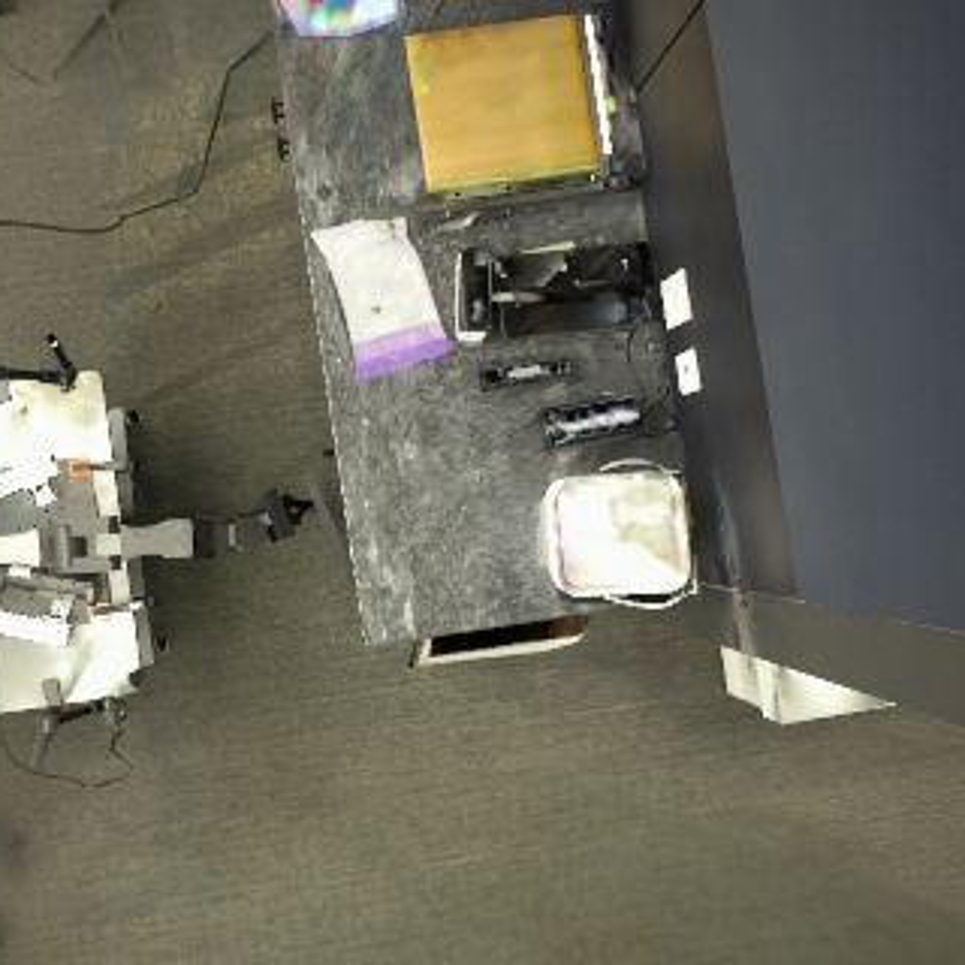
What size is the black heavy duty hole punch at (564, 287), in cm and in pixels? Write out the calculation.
Actual size ≈ 27.8 cm
Endpoints: (497, 294), (650, 279)
Size in pixels = √((650 - 497)² + (294 - 279)²) = 154 px
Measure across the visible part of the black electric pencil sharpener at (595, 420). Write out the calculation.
Actual size ≈ 17.3 cm
Endpoints: (540, 432), (638, 412)
Size in pixels = √((638 - 540)² + (432 - 412)²) = 100 px
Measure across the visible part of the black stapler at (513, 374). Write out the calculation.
Actual size ≈ 17.0 cm
Endpoints: (479, 380), (572, 365)
Size in pixels = √((572 - 479)² + (380 - 365)²) = 94 px
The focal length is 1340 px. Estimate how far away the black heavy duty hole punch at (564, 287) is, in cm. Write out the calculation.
Distance = focal length × actual size / size in pixels = 1340 × 27.8 / 154 = 241.9 cm
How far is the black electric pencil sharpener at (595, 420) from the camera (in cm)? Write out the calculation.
Distance = focal length × actual size / size in pixels = 1340 × 17.3 / 100 = 231.8 cm
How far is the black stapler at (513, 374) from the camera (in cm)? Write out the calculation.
Distance = focal length × actual size / size in pixels = 1340 × 17.0 / 94 = 242.3 cm
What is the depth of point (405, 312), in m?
2.39
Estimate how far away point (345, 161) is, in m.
2.40
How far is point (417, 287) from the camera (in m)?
2.40
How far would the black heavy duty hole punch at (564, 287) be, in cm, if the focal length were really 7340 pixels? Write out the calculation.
Distance = focal length × actual size / size in pixels = 7340 × 27.8 / 154 = 1325.0 cm
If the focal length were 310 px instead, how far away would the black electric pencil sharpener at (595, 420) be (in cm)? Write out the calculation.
Distance = focal length × actual size / size in pixels = 310 × 17.3 / 100 = 53.6 cm
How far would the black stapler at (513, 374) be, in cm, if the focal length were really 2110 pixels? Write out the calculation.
Distance = focal length × actual size / size in pixels = 2110 × 17.0 / 94 = 381.6 cm
